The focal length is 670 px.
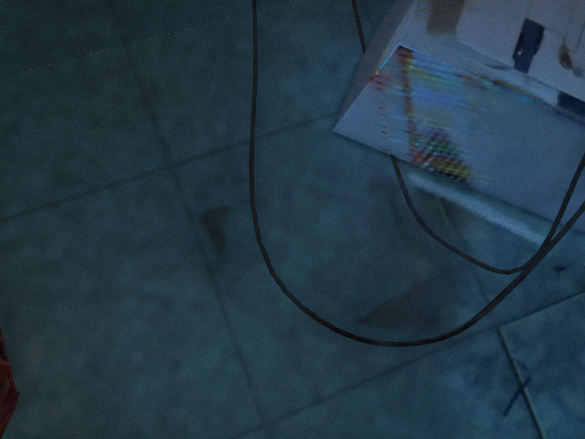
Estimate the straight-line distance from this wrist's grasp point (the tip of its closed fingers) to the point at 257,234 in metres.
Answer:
0.776

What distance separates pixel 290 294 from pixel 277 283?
0.022 m

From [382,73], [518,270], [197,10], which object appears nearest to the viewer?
[382,73]

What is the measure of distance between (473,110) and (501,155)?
4.30 inches

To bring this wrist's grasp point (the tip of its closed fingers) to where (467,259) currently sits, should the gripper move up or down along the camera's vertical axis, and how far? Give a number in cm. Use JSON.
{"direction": "down", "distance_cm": 3.5}

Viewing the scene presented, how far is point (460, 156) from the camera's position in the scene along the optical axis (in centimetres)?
85.1

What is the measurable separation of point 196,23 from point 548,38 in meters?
0.464

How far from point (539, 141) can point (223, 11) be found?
0.458 m

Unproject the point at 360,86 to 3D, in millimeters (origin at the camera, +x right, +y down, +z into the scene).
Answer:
(82, -161, 807)

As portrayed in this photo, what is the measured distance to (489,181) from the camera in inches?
35.22

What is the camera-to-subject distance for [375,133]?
875 mm

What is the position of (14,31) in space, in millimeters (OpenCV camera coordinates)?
(-361, -244, 865)

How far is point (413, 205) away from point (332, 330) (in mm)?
206

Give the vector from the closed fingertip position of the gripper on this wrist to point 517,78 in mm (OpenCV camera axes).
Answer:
(221, -160, 571)

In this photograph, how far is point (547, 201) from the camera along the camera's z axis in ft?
2.928

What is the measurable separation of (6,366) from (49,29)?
0.873m

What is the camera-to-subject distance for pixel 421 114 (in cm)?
77.7

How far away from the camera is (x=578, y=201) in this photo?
33.78 inches

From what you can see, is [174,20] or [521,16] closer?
[521,16]

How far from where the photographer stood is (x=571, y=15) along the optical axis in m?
0.690

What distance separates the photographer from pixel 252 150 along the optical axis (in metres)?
0.888

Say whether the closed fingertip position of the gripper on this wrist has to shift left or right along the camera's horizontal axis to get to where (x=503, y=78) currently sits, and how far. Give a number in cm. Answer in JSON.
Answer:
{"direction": "right", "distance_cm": 20.5}

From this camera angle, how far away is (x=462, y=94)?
27.60 inches

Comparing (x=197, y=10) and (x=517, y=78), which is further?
(x=197, y=10)

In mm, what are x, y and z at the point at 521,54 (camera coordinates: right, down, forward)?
(230, -166, 671)

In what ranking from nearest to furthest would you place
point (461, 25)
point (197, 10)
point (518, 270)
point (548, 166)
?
point (461, 25) → point (548, 166) → point (518, 270) → point (197, 10)
